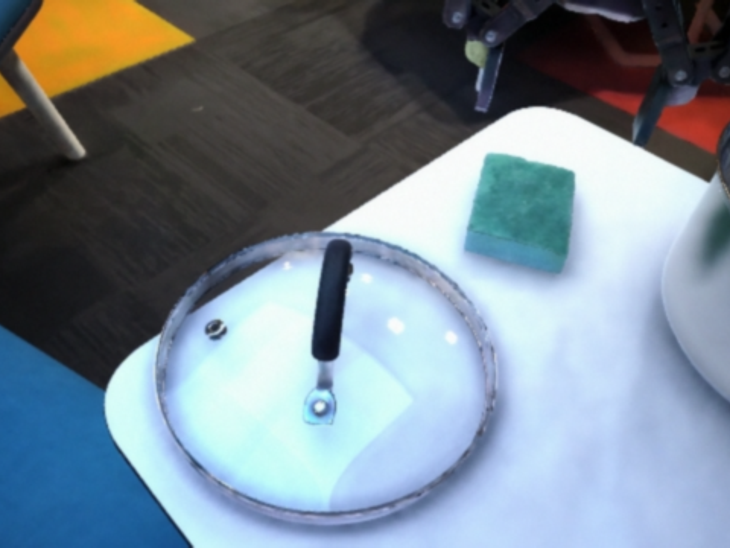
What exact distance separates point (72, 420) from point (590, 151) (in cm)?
43.9

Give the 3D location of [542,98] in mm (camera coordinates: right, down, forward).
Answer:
(450, -447, 1662)

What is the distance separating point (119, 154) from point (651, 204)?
1208 millimetres

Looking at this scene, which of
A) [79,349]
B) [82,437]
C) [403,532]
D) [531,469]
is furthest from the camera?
[79,349]

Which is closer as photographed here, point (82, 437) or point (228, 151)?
point (82, 437)

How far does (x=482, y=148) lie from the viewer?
0.471 meters

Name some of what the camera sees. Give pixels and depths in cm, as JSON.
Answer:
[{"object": "green sponge", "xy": [516, 201], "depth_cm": 40.7}, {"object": "glass pot lid", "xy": [285, 349], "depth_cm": 30.8}]

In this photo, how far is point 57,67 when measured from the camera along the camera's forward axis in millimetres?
1595

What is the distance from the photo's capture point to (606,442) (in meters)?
0.319

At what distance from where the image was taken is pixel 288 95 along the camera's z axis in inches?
62.56

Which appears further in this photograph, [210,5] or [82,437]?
[210,5]

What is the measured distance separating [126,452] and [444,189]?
253 mm

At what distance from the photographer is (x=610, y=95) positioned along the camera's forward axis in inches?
66.70

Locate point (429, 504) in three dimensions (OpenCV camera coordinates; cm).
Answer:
(2.9, 10.2, 29.2)

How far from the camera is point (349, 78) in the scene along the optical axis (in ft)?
5.439

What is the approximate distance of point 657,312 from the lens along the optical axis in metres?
0.378

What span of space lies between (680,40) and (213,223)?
1076 mm

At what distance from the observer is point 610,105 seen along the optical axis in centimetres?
166.1
